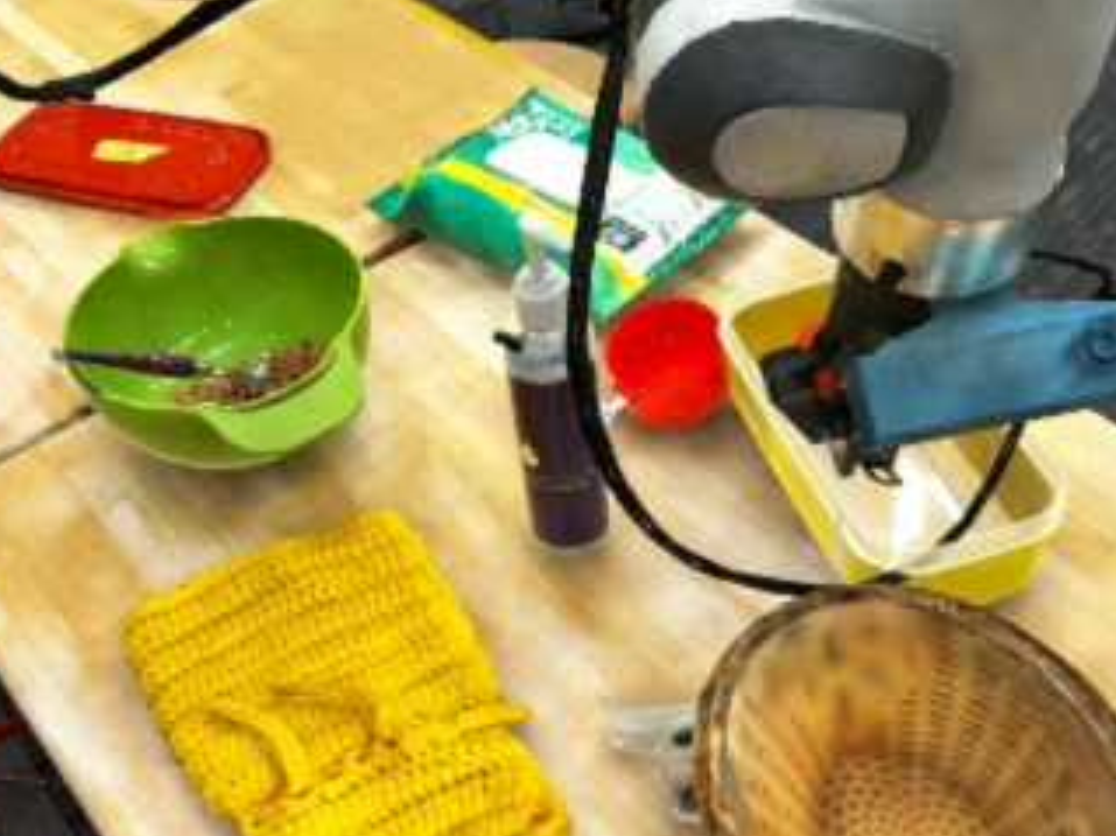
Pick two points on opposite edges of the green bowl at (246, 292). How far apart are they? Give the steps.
Real size ≈ 19.0 cm
Edge pixels: (62, 341), (369, 341)
Size in the image = 369 - 62 = 307 px
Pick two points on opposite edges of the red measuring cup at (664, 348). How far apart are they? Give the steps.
Real size ≈ 8.3 cm
Edge pixels: (664, 297), (664, 426)
Size in the image = 426 - 297 = 129 px
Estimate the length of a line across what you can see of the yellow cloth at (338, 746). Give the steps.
Real size ≈ 15.8 cm
Edge pixels: (217, 811), (492, 665)
Size in the image = √((492 - 217)² + (811 - 665)²) = 311 px
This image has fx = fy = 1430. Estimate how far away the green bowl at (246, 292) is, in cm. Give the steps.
Distance = focal length · real size / size in the image = 1430 · 19.0 / 307 = 88.5 cm
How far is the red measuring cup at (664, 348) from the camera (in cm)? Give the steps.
Distance = focal length · real size / size in the image = 1430 · 8.3 / 129 = 92.0 cm
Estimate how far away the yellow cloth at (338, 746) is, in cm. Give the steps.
Distance = focal length · real size / size in the image = 1430 · 15.8 / 311 = 72.6 cm
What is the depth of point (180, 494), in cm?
89.4
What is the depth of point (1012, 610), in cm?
75.4
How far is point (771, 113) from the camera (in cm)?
51.0
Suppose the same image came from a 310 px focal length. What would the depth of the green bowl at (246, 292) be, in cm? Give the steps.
Distance = focal length · real size / size in the image = 310 · 19.0 / 307 = 19.2 cm
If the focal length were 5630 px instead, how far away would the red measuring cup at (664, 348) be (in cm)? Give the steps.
Distance = focal length · real size / size in the image = 5630 · 8.3 / 129 = 362.2 cm
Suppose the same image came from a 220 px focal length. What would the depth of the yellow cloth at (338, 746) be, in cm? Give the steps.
Distance = focal length · real size / size in the image = 220 · 15.8 / 311 = 11.2 cm
